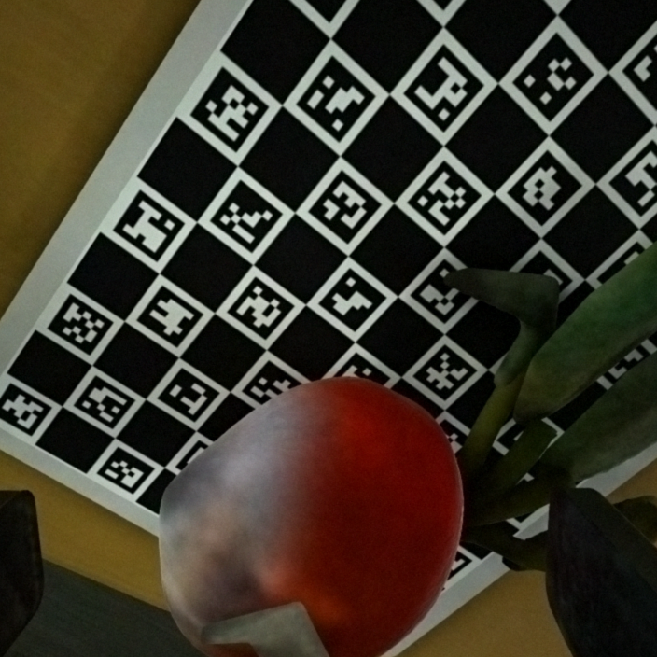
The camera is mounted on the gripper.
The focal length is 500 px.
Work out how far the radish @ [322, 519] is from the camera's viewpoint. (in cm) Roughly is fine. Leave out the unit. 11
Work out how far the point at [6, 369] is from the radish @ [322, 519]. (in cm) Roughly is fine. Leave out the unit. 12
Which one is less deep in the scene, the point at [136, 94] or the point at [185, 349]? point at [136, 94]
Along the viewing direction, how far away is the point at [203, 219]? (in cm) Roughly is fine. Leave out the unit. 14
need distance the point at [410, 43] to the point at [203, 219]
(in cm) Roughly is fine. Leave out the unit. 7
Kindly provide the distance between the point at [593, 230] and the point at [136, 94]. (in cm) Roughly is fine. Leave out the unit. 13
